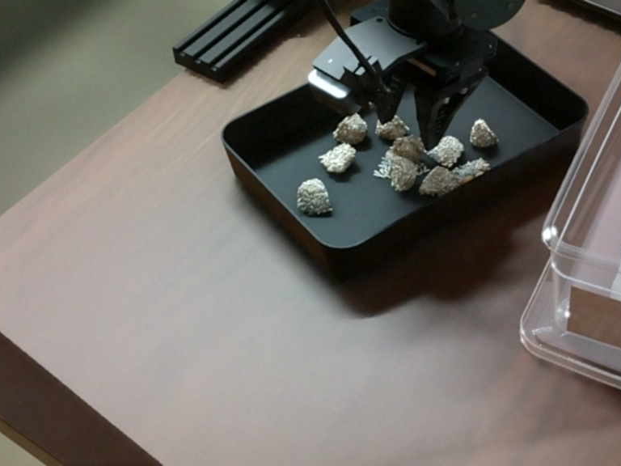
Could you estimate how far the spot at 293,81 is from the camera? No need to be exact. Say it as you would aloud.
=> One hundred ten centimetres.
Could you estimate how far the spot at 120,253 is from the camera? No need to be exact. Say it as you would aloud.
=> Ninety-six centimetres.
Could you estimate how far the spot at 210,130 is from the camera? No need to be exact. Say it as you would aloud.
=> One hundred six centimetres.
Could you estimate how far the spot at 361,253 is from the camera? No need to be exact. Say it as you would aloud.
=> Ninety centimetres.
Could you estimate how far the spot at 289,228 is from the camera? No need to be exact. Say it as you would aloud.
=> Ninety-five centimetres.
